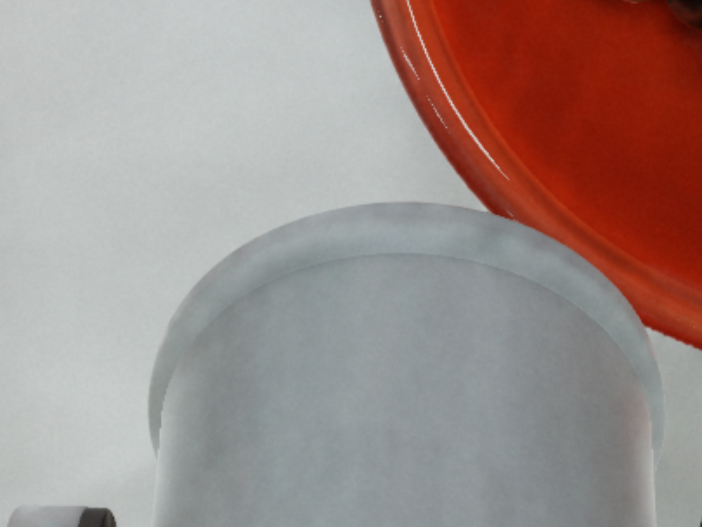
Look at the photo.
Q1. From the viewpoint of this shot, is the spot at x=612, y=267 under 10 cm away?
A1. no

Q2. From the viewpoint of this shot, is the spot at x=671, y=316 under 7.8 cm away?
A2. no

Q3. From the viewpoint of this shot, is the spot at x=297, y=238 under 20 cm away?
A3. yes

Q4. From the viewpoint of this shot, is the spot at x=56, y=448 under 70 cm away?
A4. yes

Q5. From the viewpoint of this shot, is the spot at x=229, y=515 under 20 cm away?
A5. yes

